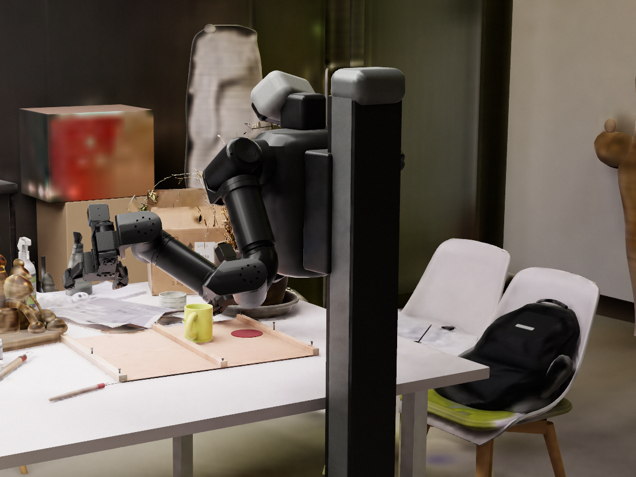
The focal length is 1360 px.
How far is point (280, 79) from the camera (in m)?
3.23
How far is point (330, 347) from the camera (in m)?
3.16
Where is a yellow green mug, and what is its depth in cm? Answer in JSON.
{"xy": [194, 321], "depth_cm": 373.6}
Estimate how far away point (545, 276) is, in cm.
436.8
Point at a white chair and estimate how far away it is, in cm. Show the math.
Pixel: (442, 294)
Edge pixels: (444, 323), (472, 240)
Size in the image = √((472 − 444)² + (323 − 240)²) = 88 px
Real size ≈ 31.6 cm
Depth = focal length × real size ÷ size in the image = 1360 × 31.6 ÷ 88 = 488.4 cm
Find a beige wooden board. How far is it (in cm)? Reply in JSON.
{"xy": [132, 354], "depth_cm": 362.9}
